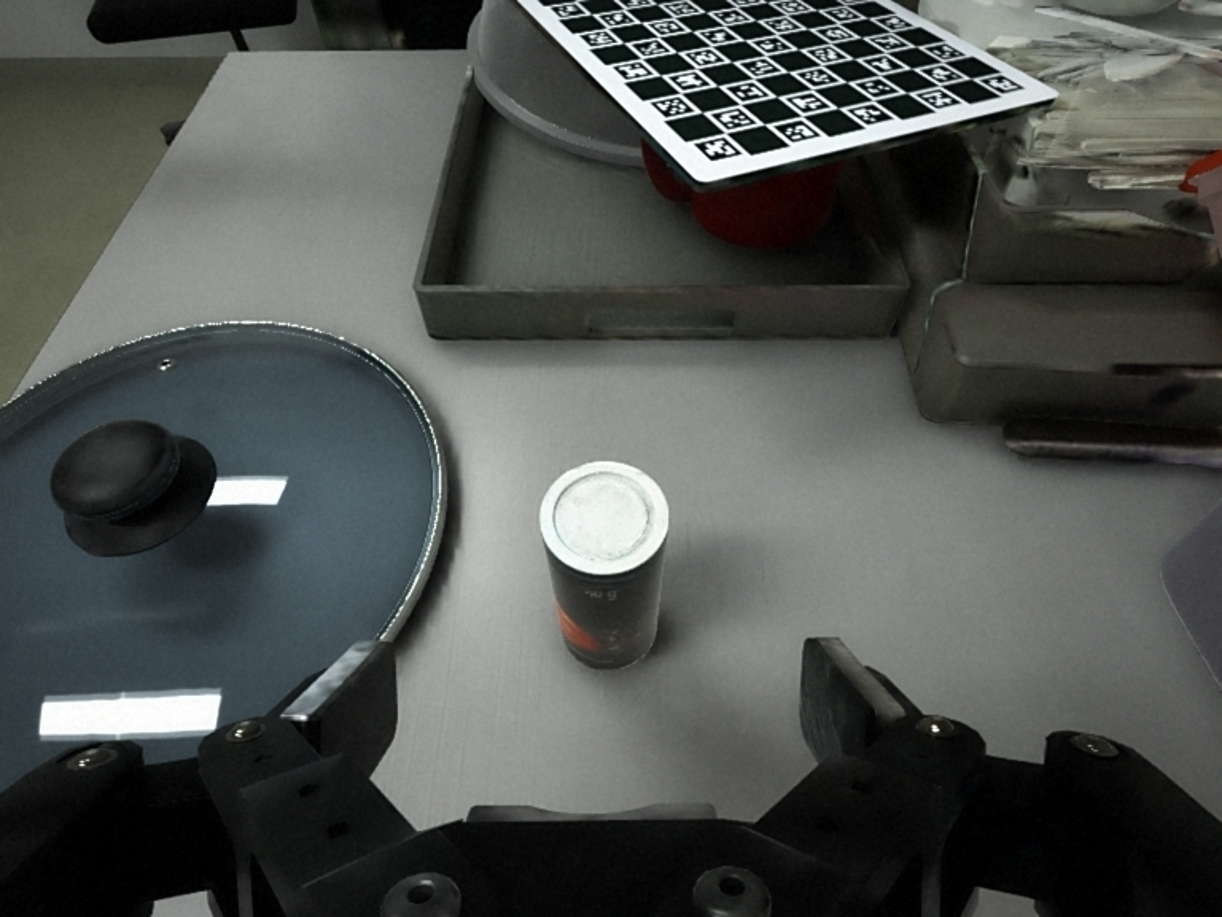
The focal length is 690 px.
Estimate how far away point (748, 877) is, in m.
0.057
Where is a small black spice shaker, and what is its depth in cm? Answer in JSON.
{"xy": [632, 613], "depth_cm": 23.4}
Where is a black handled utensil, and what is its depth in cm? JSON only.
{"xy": [1031, 438], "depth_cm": 32.8}
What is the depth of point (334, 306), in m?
0.402
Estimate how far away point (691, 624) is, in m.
0.290
